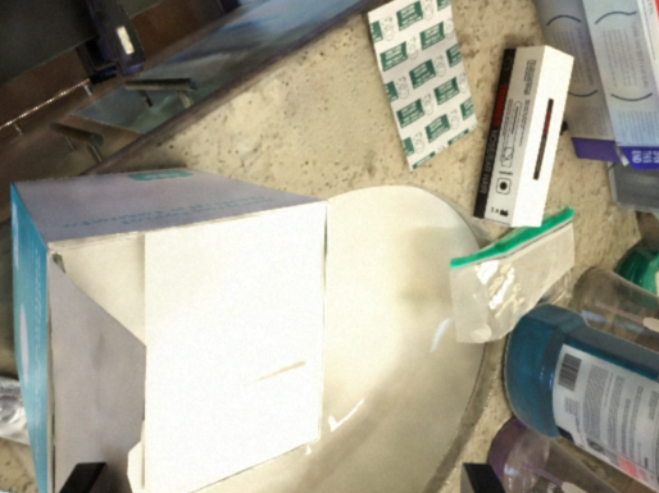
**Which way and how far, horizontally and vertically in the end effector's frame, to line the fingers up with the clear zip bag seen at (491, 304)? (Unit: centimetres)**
Right: 19.3 centimetres; down: 9.6 centimetres.

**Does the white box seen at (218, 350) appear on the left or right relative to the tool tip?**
Left.

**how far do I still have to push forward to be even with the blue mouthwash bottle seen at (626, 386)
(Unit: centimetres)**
~29.1 centimetres.

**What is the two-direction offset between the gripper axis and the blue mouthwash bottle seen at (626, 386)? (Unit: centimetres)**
Right: 27.9 centimetres; down: 13.7 centimetres.

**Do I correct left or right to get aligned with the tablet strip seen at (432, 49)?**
Right.

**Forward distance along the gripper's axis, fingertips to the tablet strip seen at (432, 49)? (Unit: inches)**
~12.2 inches.

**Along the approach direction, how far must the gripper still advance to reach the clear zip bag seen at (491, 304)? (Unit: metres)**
~0.371 metres.

